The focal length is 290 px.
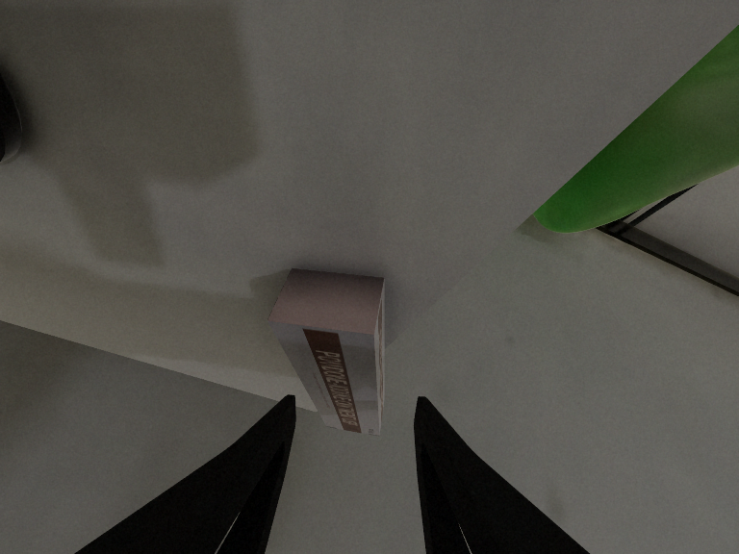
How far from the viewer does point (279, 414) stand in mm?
90

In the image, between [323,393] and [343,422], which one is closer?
[323,393]

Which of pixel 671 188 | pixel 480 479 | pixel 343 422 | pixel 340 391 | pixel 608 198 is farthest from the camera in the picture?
pixel 608 198

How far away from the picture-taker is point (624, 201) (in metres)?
0.479

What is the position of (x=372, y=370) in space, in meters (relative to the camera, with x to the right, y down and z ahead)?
(0.001, 0.030, 0.094)

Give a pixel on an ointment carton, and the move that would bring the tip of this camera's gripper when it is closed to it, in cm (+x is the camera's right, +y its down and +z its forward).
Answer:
(338, 322), offset (-0.3, -3.6, -2.9)

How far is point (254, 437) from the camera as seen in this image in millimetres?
77

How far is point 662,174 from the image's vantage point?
1.495 feet

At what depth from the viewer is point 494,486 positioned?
60mm

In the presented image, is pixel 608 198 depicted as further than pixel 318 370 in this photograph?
Yes

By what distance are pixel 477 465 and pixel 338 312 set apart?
50mm

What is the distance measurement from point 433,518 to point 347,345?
2.14 inches

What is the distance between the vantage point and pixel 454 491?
2.55 inches

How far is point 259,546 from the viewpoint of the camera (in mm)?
79

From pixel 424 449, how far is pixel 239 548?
0.058 m

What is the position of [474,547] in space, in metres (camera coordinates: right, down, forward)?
(0.020, 0.050, 0.054)

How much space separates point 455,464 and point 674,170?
2.037 feet

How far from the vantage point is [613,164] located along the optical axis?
520 mm
